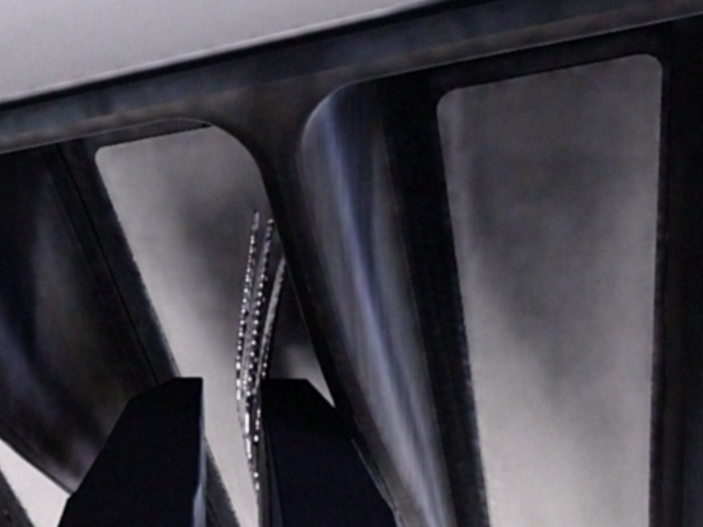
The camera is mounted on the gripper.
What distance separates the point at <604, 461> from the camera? About 15.2 cm
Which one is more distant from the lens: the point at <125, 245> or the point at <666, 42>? The point at <125, 245>
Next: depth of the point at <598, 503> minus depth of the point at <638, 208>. About 3.2 cm
